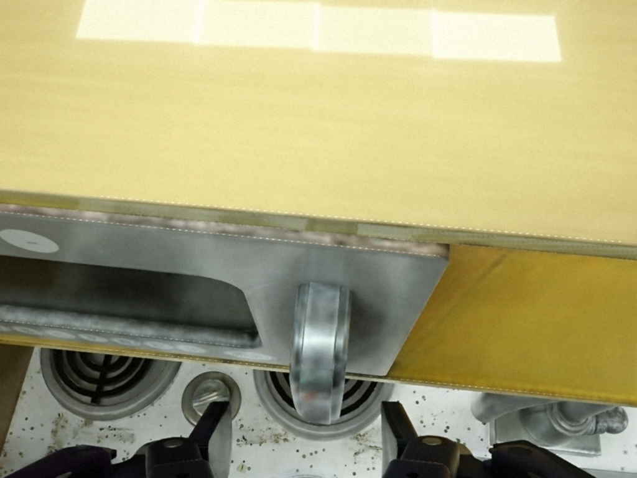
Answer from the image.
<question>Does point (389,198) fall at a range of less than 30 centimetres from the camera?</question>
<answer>yes</answer>
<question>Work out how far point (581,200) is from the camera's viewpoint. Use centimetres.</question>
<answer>13.5</answer>
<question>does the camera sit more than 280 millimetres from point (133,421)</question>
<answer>yes</answer>
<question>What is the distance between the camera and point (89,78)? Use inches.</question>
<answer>5.9</answer>
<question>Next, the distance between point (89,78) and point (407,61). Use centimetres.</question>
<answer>8.5</answer>
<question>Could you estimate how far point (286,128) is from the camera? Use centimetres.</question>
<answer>14.4</answer>
